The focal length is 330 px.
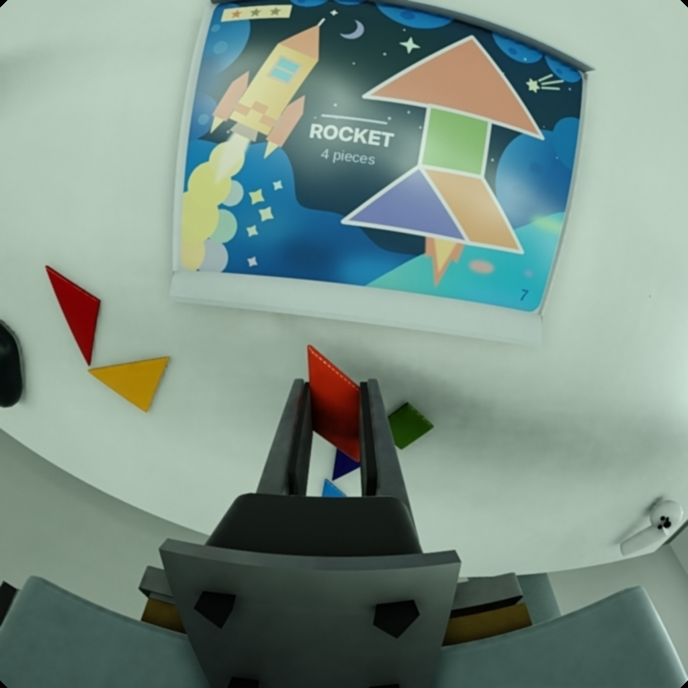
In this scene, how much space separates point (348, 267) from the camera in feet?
0.490

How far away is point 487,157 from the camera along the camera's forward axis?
0.408ft

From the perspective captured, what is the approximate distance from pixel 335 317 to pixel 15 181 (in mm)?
258

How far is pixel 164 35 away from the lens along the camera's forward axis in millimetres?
107

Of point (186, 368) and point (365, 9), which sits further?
point (186, 368)

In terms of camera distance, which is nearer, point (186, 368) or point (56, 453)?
point (186, 368)

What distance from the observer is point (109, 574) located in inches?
37.37

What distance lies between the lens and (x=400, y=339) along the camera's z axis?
0.624ft

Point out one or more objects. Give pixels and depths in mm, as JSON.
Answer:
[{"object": "red tangram triangle", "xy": [75, 304], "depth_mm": 174}, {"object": "green tangram square", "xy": [406, 427], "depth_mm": 215}]

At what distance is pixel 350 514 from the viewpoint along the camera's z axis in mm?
35

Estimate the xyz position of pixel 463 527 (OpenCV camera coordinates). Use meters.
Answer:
(0.119, 0.183, 0.281)

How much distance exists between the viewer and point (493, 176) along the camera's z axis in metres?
0.128

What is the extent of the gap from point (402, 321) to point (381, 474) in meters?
0.081

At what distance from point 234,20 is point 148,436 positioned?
28.1 centimetres

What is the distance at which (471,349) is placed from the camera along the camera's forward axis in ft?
0.634

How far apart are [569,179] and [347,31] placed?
0.416 ft

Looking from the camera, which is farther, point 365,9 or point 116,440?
point 116,440

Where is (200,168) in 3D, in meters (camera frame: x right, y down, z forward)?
(-0.067, -0.082, 0.130)
